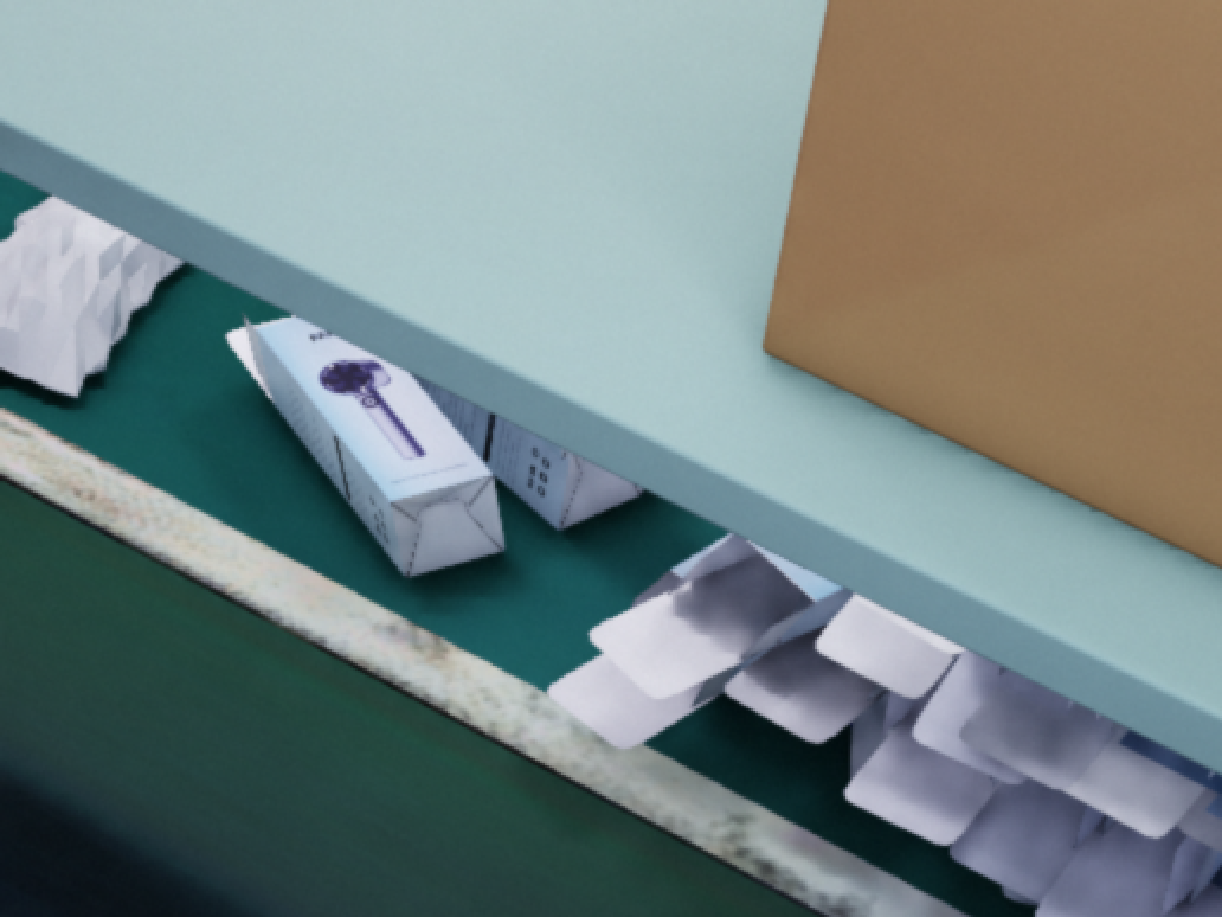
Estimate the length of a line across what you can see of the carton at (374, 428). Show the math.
True span ≈ 7.0 cm
Edge pixels: (323, 468), (423, 392)
Span in pixels = √((423 − 323)² + (468 − 392)²) = 126 px
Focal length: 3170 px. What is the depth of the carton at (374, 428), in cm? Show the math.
Depth = focal length × true span ÷ span in pixels = 3170 × 7.0 ÷ 126 = 176.1 cm
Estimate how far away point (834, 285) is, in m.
0.916
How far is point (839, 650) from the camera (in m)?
1.485
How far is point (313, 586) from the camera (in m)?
1.635
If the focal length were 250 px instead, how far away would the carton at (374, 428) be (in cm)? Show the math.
Depth = focal length × true span ÷ span in pixels = 250 × 7.0 ÷ 126 = 13.9 cm
